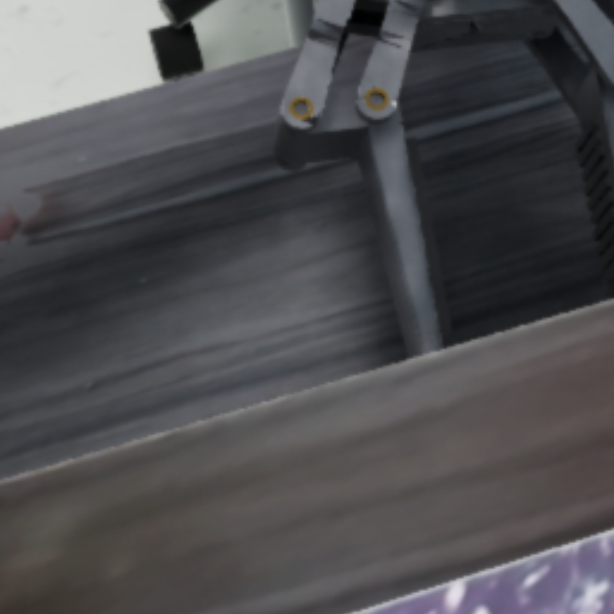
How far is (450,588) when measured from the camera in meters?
0.33

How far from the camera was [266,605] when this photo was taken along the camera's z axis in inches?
13.36

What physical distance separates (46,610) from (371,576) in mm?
64

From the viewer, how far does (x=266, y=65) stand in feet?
2.07

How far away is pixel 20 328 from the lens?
556 millimetres

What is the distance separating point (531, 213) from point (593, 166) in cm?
10.2

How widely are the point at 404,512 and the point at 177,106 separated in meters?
0.30

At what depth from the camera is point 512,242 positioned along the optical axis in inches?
21.86

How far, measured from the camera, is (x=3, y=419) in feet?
1.74

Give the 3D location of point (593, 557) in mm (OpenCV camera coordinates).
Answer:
(55, 48, 335)

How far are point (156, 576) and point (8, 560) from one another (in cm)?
3.2

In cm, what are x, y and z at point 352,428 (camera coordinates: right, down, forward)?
(1.0, 2.6, 36.8)

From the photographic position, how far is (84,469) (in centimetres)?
36.9

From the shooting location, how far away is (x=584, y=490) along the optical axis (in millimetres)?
349

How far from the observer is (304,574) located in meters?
0.34

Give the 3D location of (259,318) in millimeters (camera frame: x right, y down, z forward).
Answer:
(-15, 4, 546)
